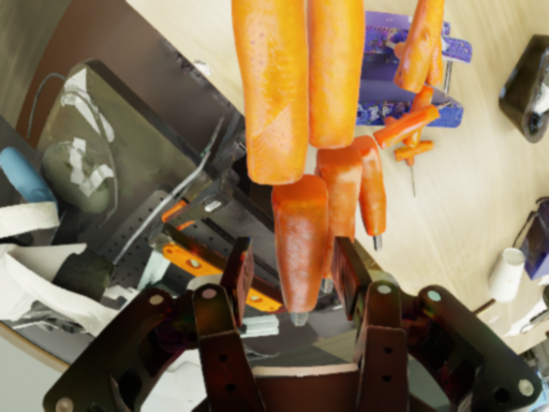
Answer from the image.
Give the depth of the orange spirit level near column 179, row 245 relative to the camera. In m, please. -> Around 0.295 meters.
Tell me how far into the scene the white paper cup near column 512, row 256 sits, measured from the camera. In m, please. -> It's roughly 0.461 meters from the lens.
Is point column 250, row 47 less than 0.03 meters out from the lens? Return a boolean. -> false
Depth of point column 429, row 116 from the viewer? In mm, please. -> Roughly 183 millimeters.
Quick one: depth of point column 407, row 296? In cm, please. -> Somewhere near 9.3 centimeters.
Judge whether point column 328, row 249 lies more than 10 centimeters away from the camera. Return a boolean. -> true
